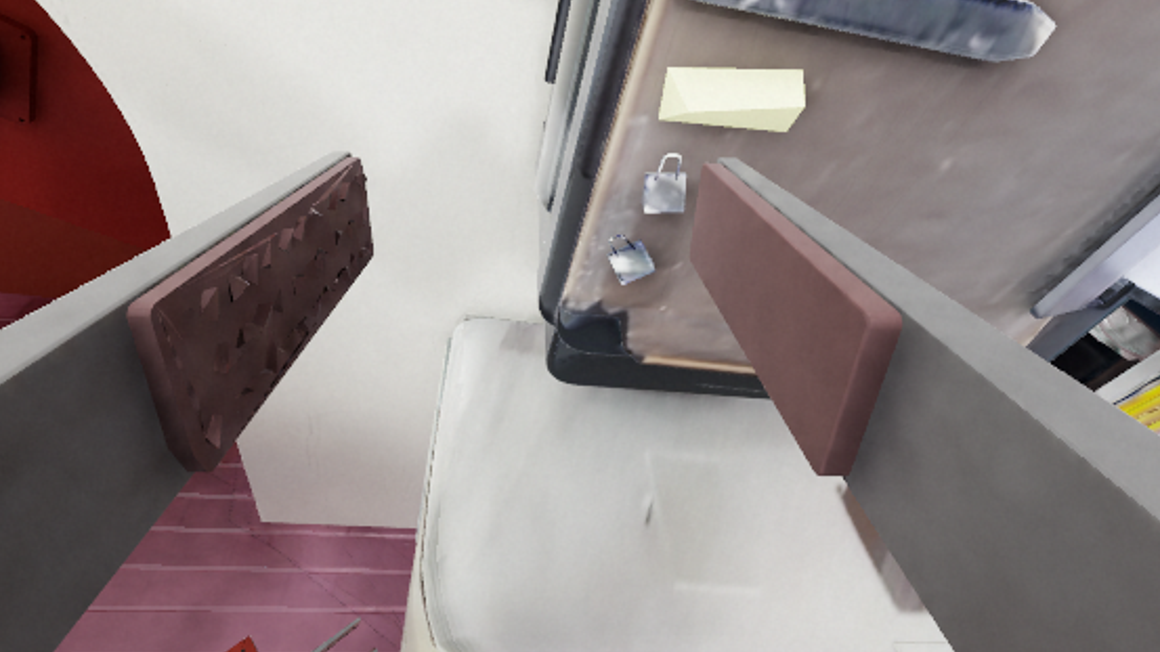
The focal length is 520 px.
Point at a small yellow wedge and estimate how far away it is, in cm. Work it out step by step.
Position in the image: (741, 107)
Edges: (663, 98), (805, 100)
Size in the image = sqrt((805 - 663)^2 + (100 - 98)^2) = 142 px
Physical size ≈ 4.6 cm
Depth = focal length * physical size / size in the image = 520 * 4.6 / 142 = 16.8 cm
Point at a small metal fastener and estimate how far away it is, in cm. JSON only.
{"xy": [657, 191], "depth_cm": 19.9}
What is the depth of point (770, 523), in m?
0.38
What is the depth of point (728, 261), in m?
0.08
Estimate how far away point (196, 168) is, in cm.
36.6
